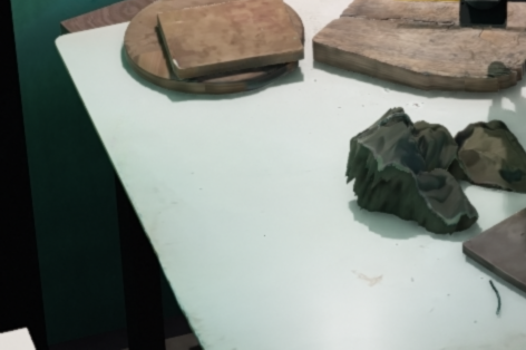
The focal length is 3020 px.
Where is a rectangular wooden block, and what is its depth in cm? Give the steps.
Position in the image: (196, 48)
Endpoints: (165, 46), (294, 26)
Size in the image = √((294 - 165)² + (46 - 26)²) = 131 px
Real size ≈ 19.2 cm
Depth = focal length · real size / size in the image = 3020 · 19.2 / 131 = 442.6 cm
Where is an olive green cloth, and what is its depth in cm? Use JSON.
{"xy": [385, 165], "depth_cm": 407.7}
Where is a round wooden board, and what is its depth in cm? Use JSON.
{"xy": [137, 35], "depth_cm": 445.3}
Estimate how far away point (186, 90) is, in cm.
435.5
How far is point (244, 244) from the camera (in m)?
4.04
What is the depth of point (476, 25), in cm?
425.3
